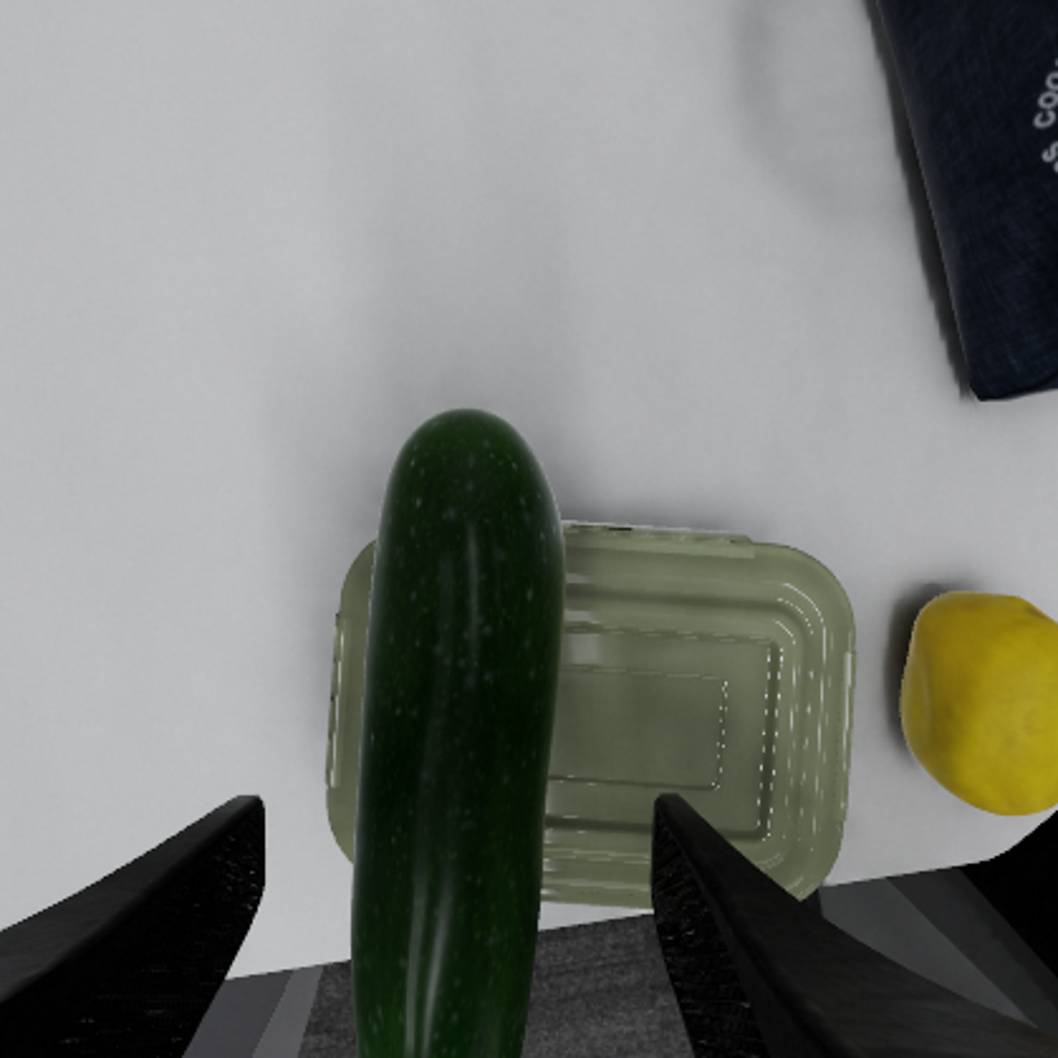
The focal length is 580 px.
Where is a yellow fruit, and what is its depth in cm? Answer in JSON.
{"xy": [965, 723], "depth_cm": 17.6}
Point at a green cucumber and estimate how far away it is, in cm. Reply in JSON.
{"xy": [483, 862], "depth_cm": 11.7}
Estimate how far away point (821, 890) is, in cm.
73.8
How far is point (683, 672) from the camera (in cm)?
15.4
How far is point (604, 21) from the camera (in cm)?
21.6
